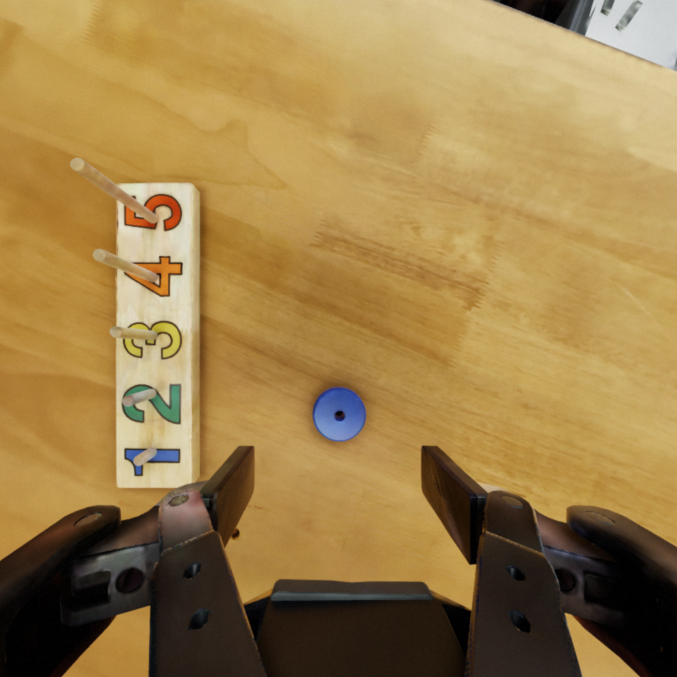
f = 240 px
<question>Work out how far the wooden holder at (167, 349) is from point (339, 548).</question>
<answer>Roughly 19.3 centimeters.</answer>
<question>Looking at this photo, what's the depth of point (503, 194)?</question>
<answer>That's 18.8 centimeters.</answer>
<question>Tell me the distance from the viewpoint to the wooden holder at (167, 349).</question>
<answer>About 16.2 centimeters from the camera.</answer>
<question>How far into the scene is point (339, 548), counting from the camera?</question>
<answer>17.8 centimeters.</answer>
